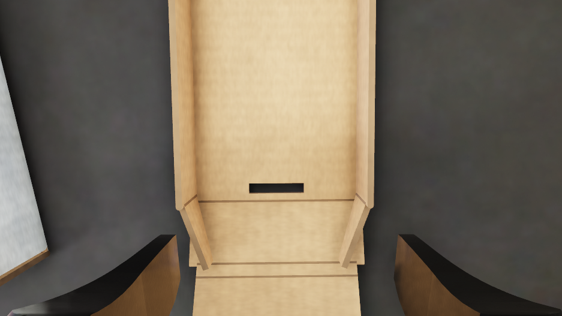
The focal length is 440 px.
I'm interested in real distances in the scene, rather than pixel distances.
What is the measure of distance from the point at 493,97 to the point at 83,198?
19.4 centimetres

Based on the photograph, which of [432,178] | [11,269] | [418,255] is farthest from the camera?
[432,178]

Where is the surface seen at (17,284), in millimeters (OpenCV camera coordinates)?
(-124, 60, 210)

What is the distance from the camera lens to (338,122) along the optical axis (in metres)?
0.198

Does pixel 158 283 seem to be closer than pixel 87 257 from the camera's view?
Yes

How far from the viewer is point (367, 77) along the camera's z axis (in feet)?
0.562

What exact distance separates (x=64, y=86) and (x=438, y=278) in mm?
175

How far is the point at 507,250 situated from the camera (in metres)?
0.207

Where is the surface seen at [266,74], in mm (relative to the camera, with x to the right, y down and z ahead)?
(-6, -37, 197)

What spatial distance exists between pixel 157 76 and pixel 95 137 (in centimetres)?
4.0

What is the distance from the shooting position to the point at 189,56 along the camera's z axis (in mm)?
190

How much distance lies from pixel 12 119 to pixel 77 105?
0.028m

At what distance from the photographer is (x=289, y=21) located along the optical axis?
0.194 metres

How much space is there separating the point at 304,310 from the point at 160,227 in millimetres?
77

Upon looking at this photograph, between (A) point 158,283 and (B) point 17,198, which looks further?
(B) point 17,198

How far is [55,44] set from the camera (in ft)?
0.655

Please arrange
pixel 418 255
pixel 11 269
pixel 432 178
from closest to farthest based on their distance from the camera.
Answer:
pixel 418 255 < pixel 11 269 < pixel 432 178

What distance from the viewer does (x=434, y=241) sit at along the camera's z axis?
207 mm

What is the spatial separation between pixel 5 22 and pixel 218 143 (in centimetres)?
10.8

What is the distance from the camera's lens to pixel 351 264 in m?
0.194

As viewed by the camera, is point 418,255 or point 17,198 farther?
point 17,198

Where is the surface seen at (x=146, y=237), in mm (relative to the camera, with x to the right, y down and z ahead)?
(-63, 37, 208)

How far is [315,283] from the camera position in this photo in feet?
0.624
